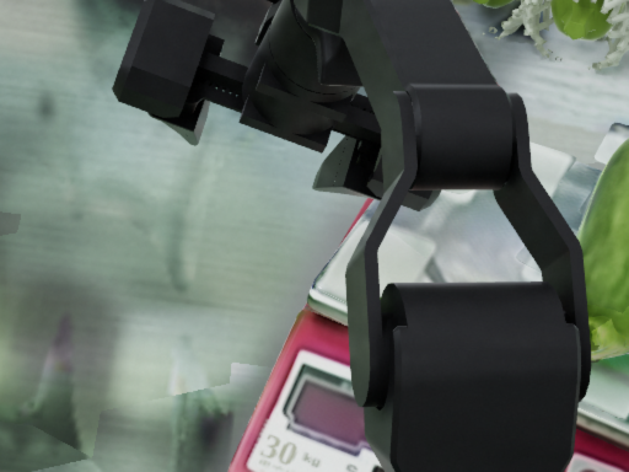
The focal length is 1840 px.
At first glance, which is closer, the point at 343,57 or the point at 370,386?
the point at 370,386

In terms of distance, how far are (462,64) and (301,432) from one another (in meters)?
0.36

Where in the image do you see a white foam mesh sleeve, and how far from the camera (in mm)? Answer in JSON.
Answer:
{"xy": [512, 22], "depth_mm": 1458}

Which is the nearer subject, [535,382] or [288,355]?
[535,382]

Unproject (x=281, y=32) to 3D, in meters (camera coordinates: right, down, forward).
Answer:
(-0.016, -0.101, 0.916)

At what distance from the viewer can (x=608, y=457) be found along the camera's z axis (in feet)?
3.32

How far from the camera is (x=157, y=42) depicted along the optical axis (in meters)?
0.98

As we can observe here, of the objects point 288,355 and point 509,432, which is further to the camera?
point 288,355

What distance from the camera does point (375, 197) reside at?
1.02 metres

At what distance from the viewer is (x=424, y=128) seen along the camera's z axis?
68.0cm

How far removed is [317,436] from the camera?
102.8 cm

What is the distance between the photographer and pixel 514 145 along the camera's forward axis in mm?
687

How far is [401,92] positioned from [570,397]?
5.14 inches

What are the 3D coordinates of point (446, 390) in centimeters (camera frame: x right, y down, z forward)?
(4.7, 5.5, 65.2)

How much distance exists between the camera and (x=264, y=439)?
1.03 m

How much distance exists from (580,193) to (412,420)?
1.719ft

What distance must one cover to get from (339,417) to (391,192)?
373mm

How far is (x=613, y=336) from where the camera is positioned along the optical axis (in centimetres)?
100.0
